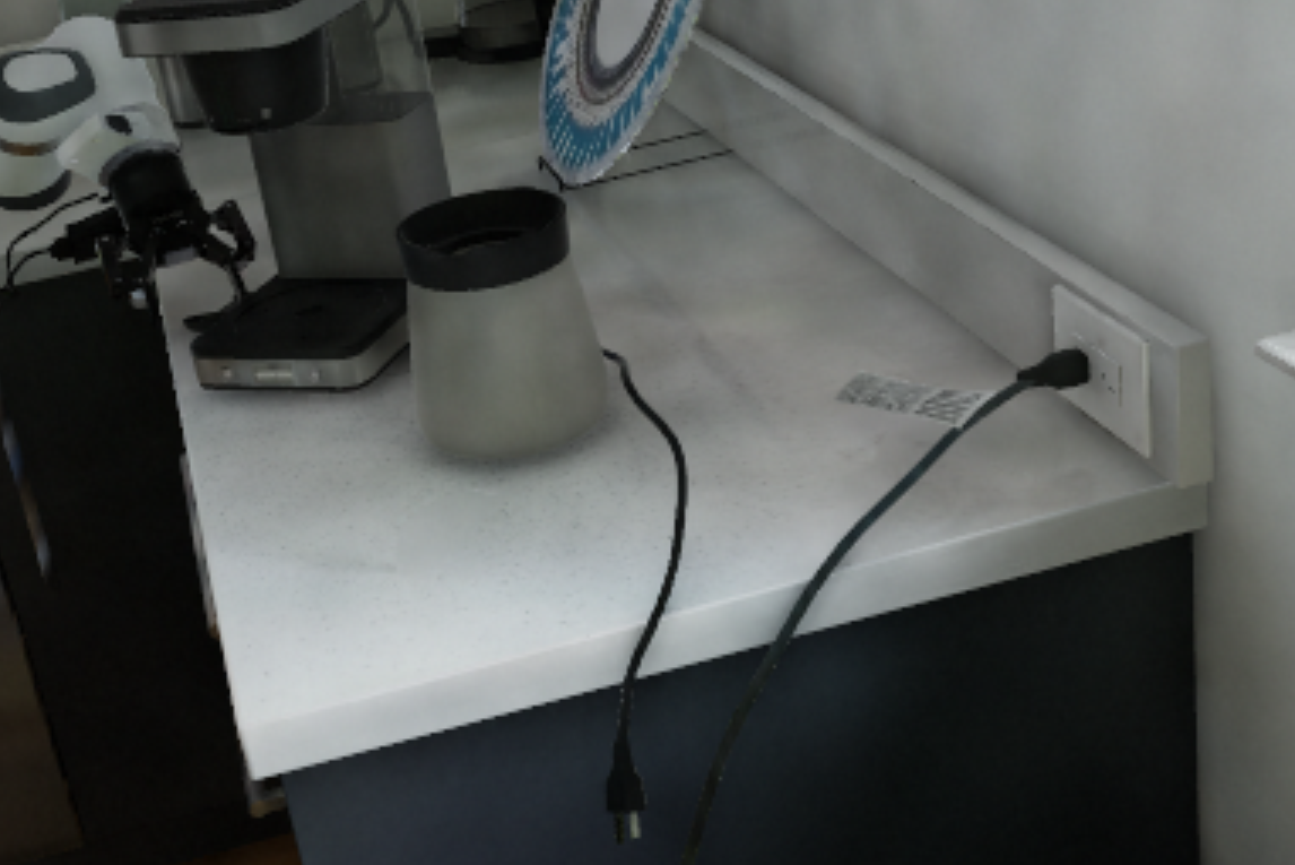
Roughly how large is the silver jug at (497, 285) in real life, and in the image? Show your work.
True span ≈ 22.1 cm
Opposite edges: (486, 190), (519, 457)
Apparent span = √((519 - 486)² + (457 - 190)²) = 269 px
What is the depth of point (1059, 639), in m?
1.325
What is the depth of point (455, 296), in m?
1.435
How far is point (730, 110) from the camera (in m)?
2.061
